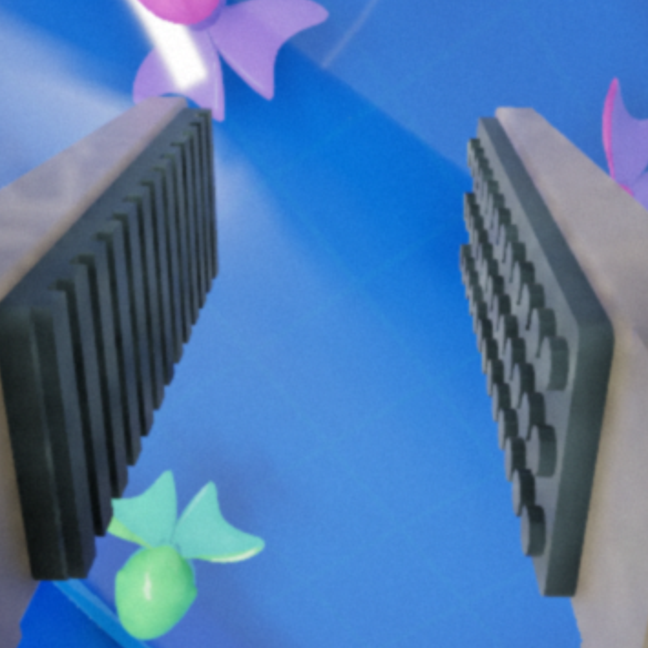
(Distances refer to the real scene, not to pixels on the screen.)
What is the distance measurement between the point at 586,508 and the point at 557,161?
35 millimetres

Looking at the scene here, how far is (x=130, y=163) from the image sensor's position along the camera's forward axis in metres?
0.08

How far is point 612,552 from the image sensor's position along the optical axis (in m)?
0.05

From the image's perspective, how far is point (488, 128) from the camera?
0.09m

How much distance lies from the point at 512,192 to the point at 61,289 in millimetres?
37

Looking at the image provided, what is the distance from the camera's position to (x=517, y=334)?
6.8cm

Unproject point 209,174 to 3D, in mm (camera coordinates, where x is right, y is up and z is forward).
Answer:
(-12, 16, 98)

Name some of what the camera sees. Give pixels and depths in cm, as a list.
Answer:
- green toy fish (146,594): 19.4 cm

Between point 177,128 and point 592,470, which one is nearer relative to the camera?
point 592,470

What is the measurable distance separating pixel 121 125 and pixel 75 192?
22mm

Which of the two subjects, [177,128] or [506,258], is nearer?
[506,258]

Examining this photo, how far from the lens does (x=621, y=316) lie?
0.05 meters

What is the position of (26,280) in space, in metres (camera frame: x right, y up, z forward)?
(-0.017, 0.003, 0.054)

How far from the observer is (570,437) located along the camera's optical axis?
5.1 centimetres

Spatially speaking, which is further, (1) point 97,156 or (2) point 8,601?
(1) point 97,156

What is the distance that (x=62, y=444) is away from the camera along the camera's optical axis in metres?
0.05

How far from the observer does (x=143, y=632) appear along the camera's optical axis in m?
0.20
